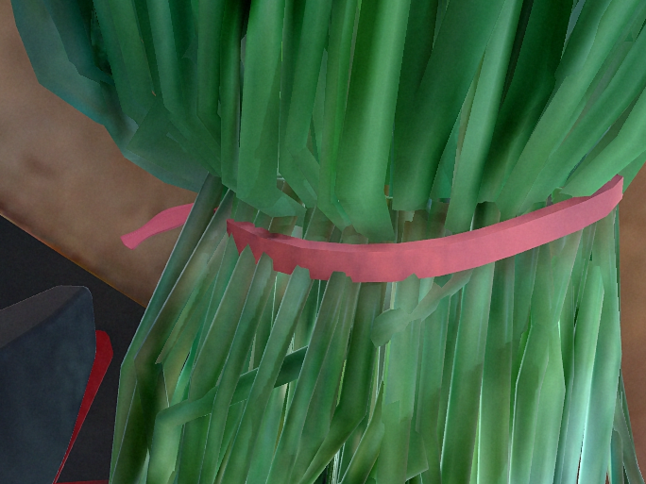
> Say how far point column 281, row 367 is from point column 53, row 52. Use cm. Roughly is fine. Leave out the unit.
6
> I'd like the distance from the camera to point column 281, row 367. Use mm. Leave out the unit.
123
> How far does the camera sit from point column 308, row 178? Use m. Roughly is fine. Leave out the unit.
0.11
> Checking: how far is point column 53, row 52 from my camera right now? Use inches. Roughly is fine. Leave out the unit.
5
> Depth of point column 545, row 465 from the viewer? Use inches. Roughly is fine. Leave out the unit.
5
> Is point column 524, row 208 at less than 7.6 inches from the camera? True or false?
true
